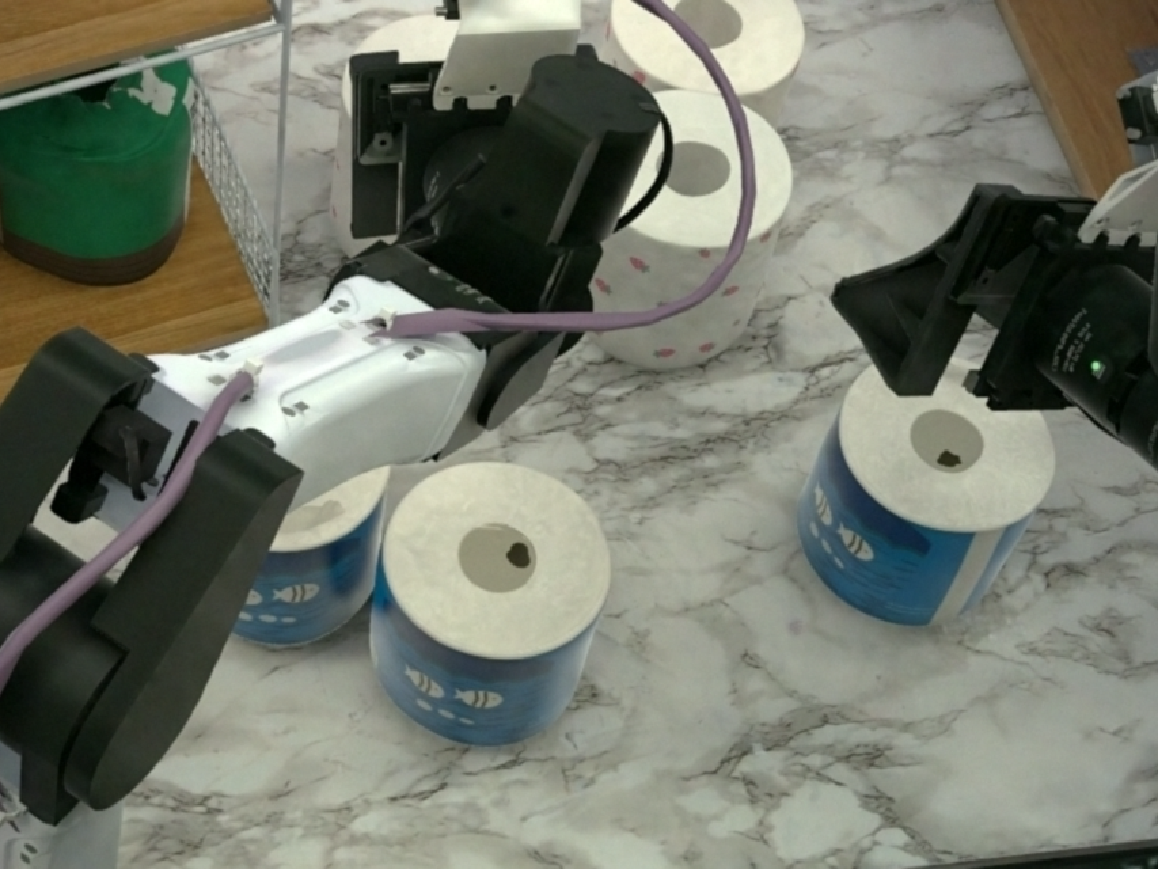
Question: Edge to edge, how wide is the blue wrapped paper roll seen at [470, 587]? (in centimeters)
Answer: Looks like 11.0 centimetres.

